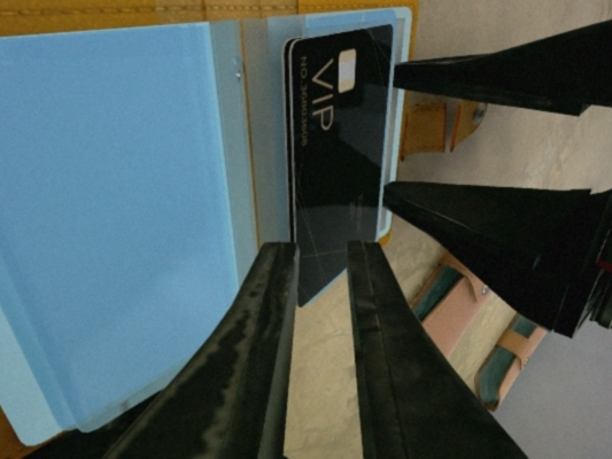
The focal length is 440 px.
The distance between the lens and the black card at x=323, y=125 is 5 inches.
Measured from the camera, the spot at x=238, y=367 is 3 inches away.
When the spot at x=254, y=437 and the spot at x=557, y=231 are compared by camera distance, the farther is the spot at x=557, y=231.
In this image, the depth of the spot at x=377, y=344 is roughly 3 inches.
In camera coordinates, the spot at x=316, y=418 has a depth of 9 inches.
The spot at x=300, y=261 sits 6 inches from the camera.
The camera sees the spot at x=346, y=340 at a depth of 9 inches.
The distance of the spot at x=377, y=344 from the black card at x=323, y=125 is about 3 inches.
